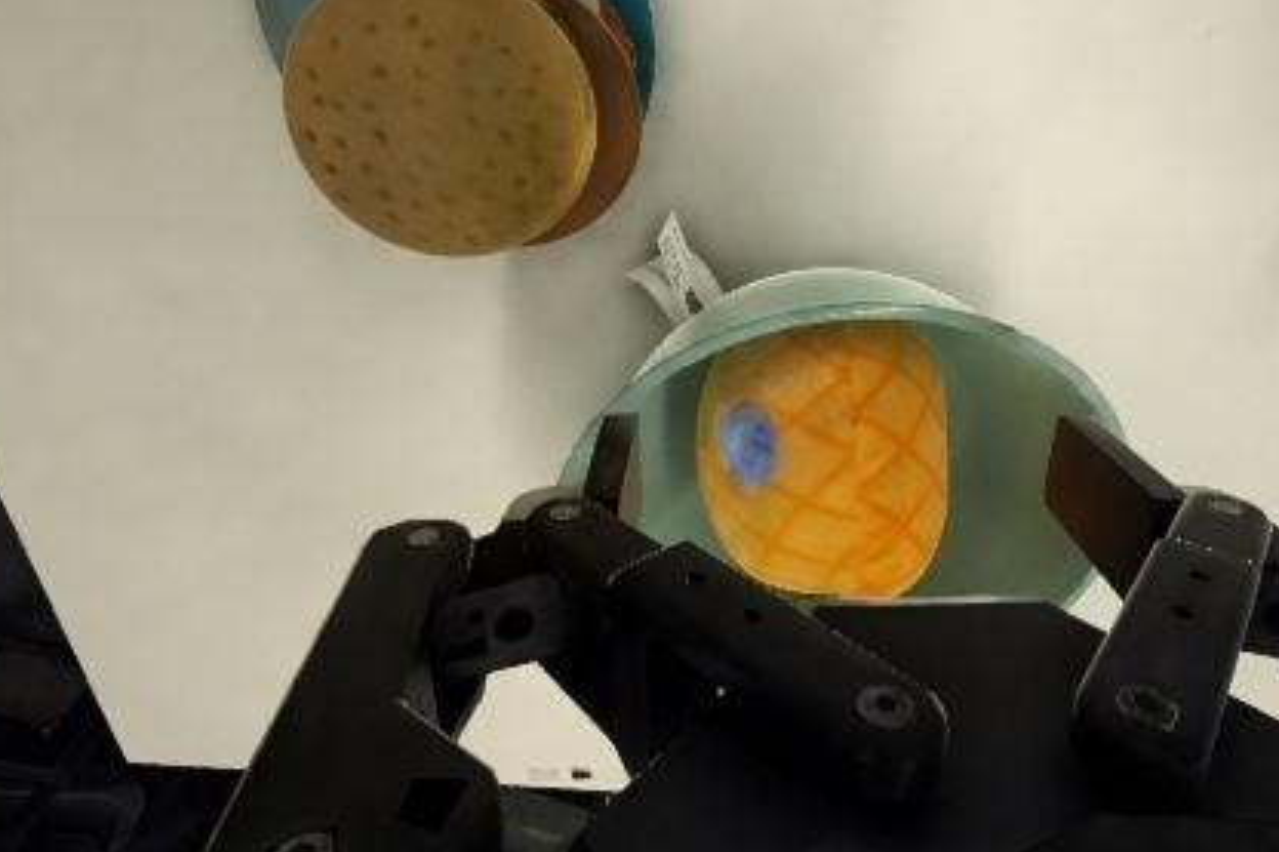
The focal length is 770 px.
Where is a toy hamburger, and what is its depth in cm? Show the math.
Pixel: (447, 139)
Edge pixels: (282, 107), (593, 107)
Size in the image = 593 - 282 = 311 px
Actual size ≈ 6.4 cm
Depth = focal length * actual size / size in the image = 770 * 6.4 / 311 = 15.8 cm
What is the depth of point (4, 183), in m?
0.24
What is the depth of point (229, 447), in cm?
30.5
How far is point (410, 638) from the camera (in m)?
0.09
